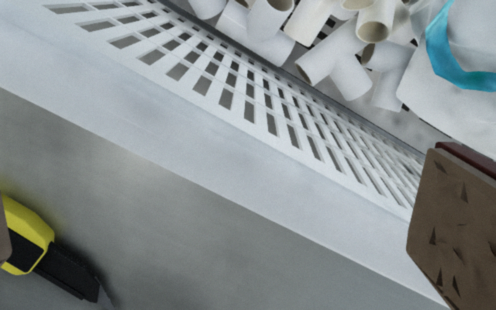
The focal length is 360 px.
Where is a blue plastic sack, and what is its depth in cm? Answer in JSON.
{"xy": [436, 29], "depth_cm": 15.4}
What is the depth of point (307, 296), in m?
0.267
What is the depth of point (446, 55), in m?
0.165
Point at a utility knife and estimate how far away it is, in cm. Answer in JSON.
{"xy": [34, 255], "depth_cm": 22.3}
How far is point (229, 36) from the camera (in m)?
0.204
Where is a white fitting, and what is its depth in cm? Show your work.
Pixel: (342, 53)
Opposite edges: (323, 38), (365, 92)
Span in pixels = √((365 - 323)² + (92 - 38)²) = 68 px
True span ≈ 4.0 cm
Depth = focal length · true span / span in pixels = 360 · 4.0 / 68 = 21.2 cm
